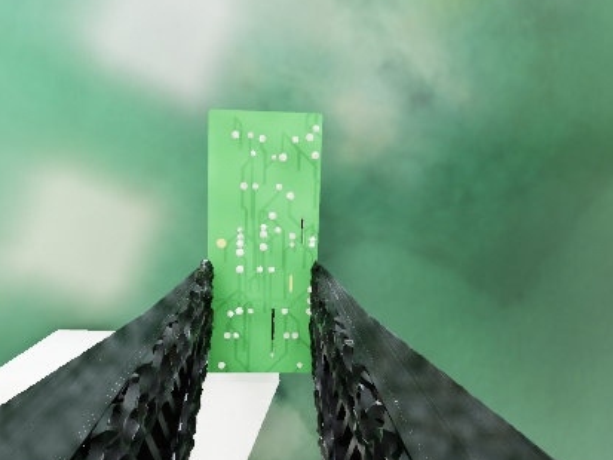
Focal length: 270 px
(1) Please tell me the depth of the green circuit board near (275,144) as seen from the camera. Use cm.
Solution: 8 centimeters
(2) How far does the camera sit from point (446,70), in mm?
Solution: 161 millimeters
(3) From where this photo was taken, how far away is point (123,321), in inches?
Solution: 6 inches
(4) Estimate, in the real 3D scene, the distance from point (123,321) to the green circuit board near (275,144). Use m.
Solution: 0.15 meters
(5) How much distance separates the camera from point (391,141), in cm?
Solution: 16 centimeters
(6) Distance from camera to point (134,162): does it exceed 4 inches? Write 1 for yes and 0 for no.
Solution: 1
